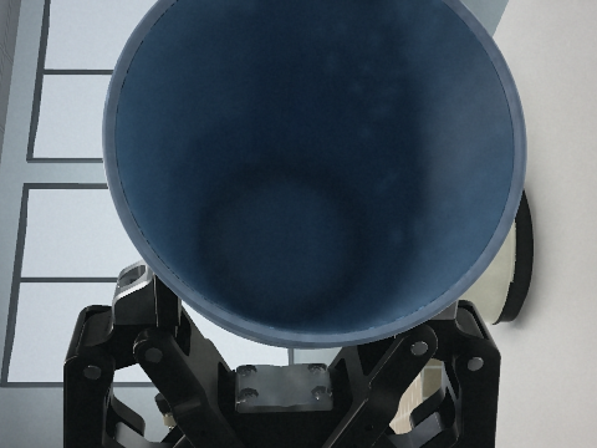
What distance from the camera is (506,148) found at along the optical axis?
0.138 meters

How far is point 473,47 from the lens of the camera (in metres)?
0.142

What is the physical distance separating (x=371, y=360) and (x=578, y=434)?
31.6cm

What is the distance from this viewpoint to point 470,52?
0.144 meters

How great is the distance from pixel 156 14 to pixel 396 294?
8.5 cm

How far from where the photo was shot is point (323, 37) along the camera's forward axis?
6.73 inches

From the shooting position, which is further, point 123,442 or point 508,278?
point 508,278

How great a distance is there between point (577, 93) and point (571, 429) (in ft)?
0.749

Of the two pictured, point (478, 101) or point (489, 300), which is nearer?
point (478, 101)

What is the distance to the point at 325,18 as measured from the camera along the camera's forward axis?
0.163m

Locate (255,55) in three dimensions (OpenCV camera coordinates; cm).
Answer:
(-1.0, -4.0, 17.6)

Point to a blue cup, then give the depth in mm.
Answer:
[224,147], 213 mm

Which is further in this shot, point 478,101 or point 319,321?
point 319,321

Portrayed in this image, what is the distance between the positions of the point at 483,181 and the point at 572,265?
389mm

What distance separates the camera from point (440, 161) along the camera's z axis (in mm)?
174

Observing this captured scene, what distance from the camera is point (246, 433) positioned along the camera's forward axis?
23.4 centimetres

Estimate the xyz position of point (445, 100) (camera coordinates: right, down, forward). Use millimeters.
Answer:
(32, -27, 162)

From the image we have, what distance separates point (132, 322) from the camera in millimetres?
216
